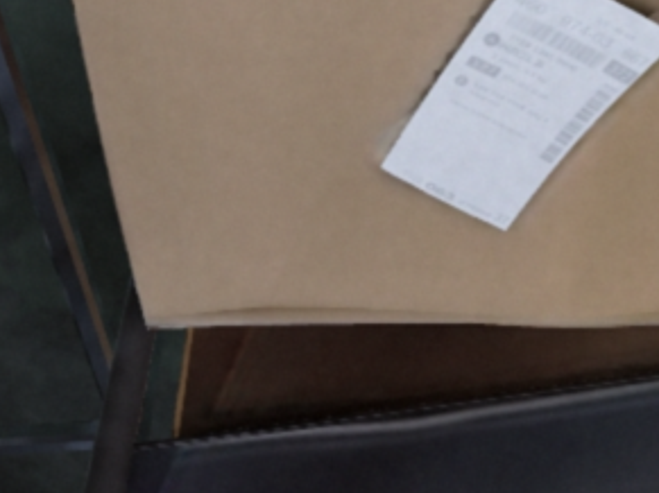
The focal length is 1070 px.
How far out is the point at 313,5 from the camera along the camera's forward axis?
18.26 inches

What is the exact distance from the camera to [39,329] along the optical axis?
1.471 metres

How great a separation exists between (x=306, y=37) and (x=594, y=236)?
7.55 inches

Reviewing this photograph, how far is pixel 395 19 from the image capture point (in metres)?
0.471

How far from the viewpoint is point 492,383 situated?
815 mm

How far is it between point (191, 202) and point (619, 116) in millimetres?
215

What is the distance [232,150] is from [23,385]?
1.141 meters

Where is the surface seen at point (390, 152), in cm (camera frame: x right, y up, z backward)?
(3.0, 4.6, -51.9)

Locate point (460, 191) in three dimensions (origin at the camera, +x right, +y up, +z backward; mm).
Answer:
(65, 28, -530)

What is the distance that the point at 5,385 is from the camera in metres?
1.558

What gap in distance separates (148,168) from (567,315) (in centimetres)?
24.4

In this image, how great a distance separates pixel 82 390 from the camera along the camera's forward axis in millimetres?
1566

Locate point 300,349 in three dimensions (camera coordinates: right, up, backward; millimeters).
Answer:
(-24, -83, -861)

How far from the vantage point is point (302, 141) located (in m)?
0.518

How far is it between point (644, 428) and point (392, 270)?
268mm

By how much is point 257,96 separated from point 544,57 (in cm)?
13.2

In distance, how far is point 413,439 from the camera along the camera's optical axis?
29.69 inches

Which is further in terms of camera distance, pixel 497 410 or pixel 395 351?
pixel 395 351

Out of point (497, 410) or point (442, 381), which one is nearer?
point (497, 410)

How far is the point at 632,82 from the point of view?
1.578ft
